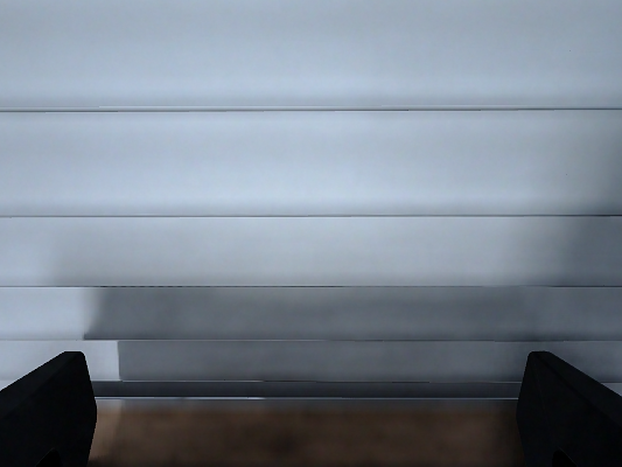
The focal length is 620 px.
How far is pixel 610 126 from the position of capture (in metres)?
0.069

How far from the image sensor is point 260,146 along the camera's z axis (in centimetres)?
7.0

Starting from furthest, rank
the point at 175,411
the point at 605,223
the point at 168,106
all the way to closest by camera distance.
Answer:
the point at 175,411 → the point at 605,223 → the point at 168,106

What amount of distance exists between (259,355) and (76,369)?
0.105ft

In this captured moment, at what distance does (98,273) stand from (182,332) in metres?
0.019

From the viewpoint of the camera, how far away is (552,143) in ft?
0.227

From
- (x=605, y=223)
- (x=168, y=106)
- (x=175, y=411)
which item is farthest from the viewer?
(x=175, y=411)

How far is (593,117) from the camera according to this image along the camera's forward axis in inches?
2.69

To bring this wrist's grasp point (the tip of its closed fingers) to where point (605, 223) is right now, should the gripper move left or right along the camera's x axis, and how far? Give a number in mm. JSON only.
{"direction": "right", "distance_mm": 40}

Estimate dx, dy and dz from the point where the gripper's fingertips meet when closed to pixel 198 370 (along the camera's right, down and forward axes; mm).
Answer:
(-20, 1, 13)

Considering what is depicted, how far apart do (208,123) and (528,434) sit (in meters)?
0.069

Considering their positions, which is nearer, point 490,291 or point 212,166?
point 212,166

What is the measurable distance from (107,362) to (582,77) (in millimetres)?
91

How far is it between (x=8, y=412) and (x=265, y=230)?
0.038 m

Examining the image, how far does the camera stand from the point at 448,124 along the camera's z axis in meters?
0.069

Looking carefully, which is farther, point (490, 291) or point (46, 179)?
point (490, 291)

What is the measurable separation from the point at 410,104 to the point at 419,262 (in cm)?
3.1

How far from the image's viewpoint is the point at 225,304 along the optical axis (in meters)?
0.098

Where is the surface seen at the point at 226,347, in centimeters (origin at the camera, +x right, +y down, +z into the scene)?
(-1.5, 2.0, 11.1)

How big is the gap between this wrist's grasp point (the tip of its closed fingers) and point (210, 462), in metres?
0.024

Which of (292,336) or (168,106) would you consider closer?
(168,106)

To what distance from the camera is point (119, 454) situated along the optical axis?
0.355ft

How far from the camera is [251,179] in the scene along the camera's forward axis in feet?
0.233

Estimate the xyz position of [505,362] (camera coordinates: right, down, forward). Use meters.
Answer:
(0.035, 0.023, 0.112)

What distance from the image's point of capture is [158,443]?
109 mm

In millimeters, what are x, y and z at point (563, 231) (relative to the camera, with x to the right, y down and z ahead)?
(34, 0, 83)
